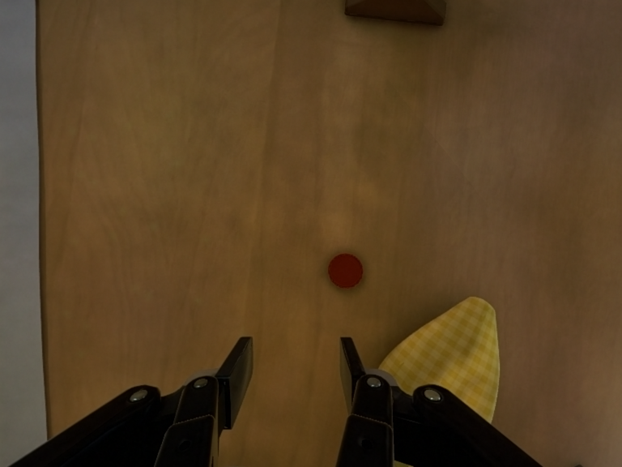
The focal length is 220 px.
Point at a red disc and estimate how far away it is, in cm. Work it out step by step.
Location: (342, 267)
Edges: (332, 257), (357, 282)
Size in pixels = sqrt((357 - 332)**2 + (282 - 257)**2) = 35 px
Physical size ~ 3.2 cm
Distance from the camera = focal length * physical size / size in pixels = 220 * 3.2 / 35 = 20.1 cm
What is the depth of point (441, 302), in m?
0.21
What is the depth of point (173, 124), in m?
0.20
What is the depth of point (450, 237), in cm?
21.0
